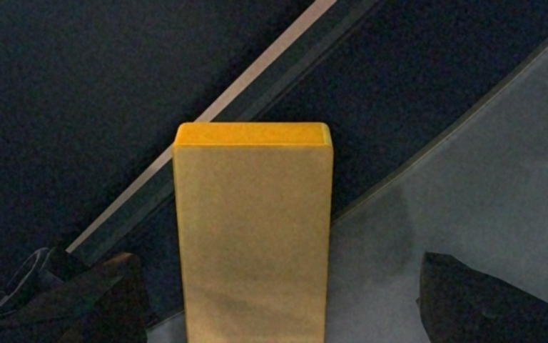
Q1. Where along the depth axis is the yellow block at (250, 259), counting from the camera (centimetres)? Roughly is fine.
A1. Approx. 12 cm.

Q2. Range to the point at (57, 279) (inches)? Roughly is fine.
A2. Approx. 5 in.

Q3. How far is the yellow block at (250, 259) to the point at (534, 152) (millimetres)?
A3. Approx. 60 mm.

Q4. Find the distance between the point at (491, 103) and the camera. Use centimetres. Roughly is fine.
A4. Approx. 12 cm.

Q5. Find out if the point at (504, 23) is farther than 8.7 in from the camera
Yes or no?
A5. No.

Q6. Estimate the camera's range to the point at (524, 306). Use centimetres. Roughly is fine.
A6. Approx. 10 cm.

